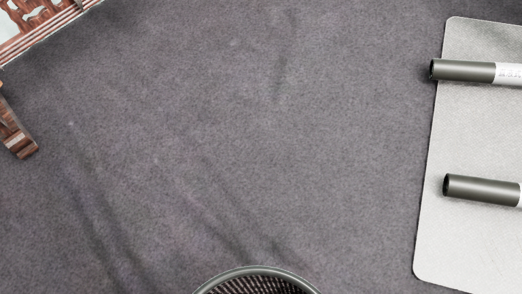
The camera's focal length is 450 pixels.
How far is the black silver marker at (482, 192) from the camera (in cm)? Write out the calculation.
Physical size ≈ 1.7 cm
Edges: (481, 202), (484, 177)
Size in pixels = √((484 - 481)² + (202 - 177)²) = 25 px
Depth = focal length · physical size / size in pixels = 450 · 1.7 / 25 = 30.6 cm
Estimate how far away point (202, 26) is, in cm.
43.1
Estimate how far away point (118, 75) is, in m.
0.416
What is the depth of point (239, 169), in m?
0.361
